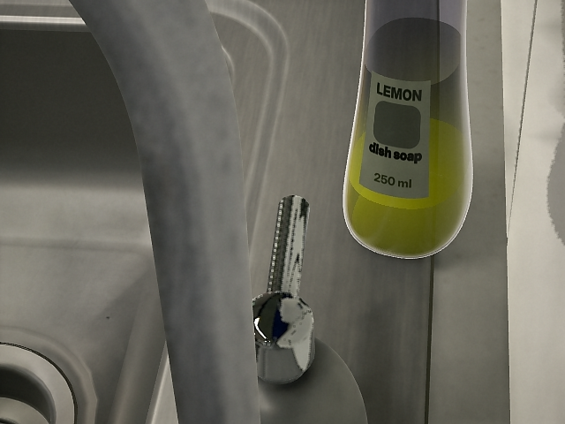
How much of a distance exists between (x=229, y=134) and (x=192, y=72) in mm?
17

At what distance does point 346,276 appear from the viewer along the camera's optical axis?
48.5 centimetres

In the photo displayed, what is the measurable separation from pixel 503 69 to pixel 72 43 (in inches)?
9.24

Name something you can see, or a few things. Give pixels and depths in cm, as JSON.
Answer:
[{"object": "faucet handle", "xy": [285, 365], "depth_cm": 38.4}, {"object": "yellow dish soap bottle", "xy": [408, 128], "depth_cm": 44.5}, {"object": "faucet spout", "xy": [210, 252], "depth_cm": 20.9}]

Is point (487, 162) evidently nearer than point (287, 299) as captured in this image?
No

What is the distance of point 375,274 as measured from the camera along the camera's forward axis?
0.485 metres

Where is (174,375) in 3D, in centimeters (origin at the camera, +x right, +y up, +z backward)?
(-2.2, -3.3, -23.8)

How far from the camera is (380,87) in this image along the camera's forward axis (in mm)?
439

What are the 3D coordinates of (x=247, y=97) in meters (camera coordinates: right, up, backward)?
(-0.017, 0.056, -0.586)

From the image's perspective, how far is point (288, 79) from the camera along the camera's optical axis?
0.581 metres

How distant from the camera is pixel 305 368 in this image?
0.391 m

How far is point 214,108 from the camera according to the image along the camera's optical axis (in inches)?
7.43

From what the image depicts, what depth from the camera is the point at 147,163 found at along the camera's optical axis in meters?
0.198

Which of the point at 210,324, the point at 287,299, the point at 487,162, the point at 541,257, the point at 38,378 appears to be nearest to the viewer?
the point at 210,324

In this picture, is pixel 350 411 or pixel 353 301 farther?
pixel 353 301

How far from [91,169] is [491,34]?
0.806 feet

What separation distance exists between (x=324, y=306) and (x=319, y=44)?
0.578 ft

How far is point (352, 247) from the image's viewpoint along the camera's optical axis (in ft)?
1.629
